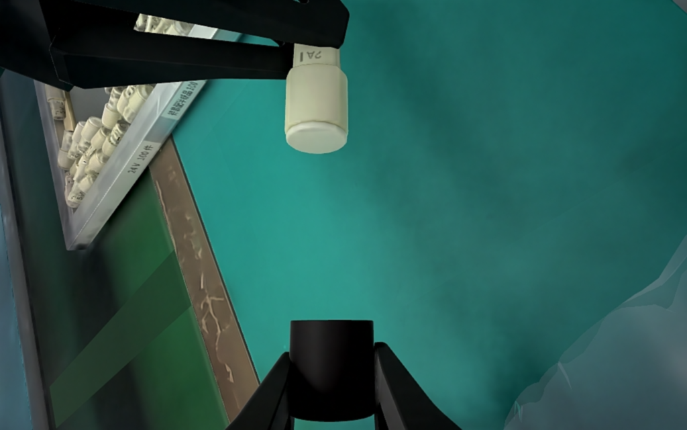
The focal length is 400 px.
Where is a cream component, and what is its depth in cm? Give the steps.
Pixel: (308, 82)
Edge pixels: (315, 153), (319, 47)
Apparent size = sqrt((319 - 315)**2 + (153 - 47)**2) = 106 px
Real size ~ 3.3 cm
Depth = focal length * real size / apparent size = 400 * 3.3 / 106 = 12.5 cm
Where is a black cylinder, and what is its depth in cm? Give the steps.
Pixel: (341, 385)
Edge pixels: (291, 371), (374, 370)
Apparent size = sqrt((374 - 291)**2 + (371 - 370)**2) = 83 px
Real size ~ 2.0 cm
Depth = focal length * real size / apparent size = 400 * 2.0 / 83 = 9.6 cm
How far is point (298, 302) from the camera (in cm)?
26.8
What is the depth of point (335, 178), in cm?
25.1
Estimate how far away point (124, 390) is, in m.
0.42
